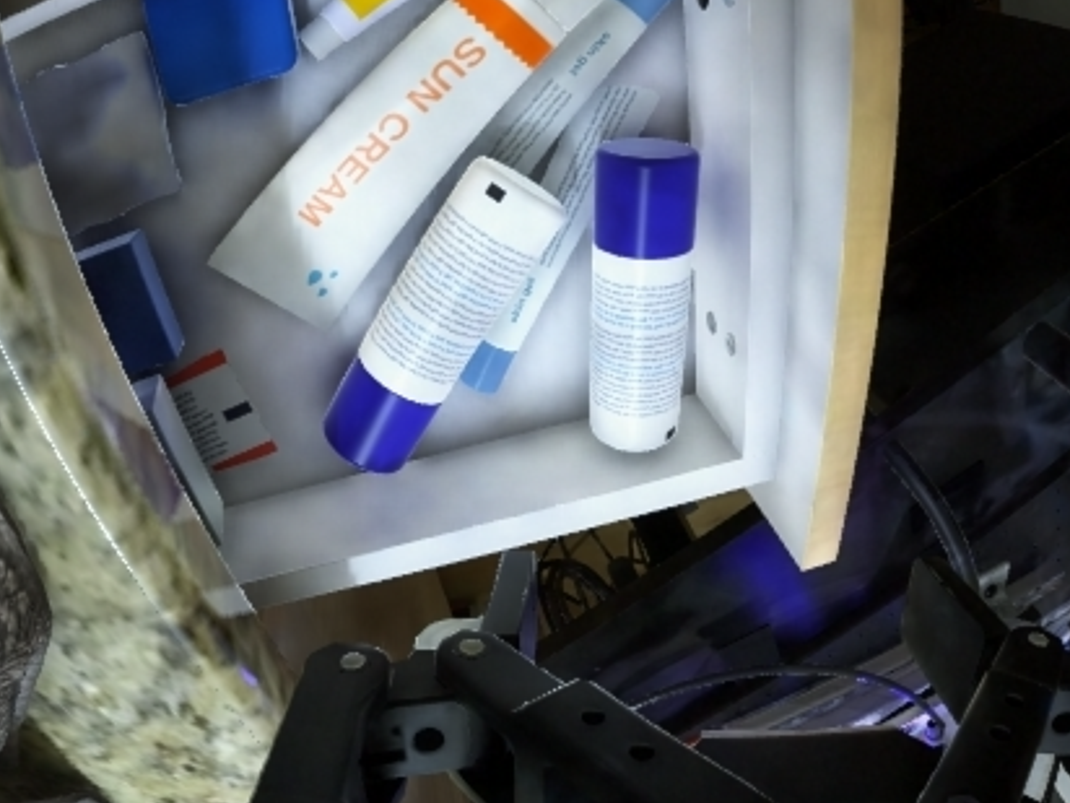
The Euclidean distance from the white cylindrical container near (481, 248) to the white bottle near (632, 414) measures 9.0 centimetres.
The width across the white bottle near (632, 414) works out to 3.5 centimetres.
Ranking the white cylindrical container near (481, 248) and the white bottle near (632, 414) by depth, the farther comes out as the white bottle.
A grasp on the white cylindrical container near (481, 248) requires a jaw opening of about 3.6 centimetres.
